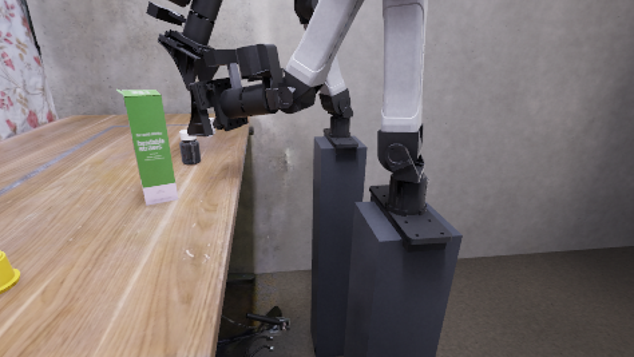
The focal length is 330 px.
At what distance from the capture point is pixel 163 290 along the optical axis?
39.3cm

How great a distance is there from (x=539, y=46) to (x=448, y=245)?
149.3 cm

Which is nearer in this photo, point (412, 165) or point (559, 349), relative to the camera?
point (412, 165)

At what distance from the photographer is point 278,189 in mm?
1617

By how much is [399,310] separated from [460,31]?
135.5 centimetres

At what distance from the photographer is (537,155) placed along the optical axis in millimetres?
1773

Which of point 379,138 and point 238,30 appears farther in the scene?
point 238,30

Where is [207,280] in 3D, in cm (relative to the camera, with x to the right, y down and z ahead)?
(-14.0, 13.0, 41.4)

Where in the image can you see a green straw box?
(143, 118)

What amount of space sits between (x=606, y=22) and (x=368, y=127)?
1.195m

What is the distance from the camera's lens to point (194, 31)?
27.90 inches

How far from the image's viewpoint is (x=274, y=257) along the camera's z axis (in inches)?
69.09

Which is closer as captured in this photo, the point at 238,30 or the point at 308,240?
the point at 238,30

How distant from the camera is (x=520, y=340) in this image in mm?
1411

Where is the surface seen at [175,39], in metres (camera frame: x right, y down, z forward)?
(-0.315, -0.309, 0.727)

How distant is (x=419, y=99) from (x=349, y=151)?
47.1 centimetres

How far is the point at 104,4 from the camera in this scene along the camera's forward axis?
1.238 metres

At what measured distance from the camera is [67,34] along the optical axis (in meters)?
1.252
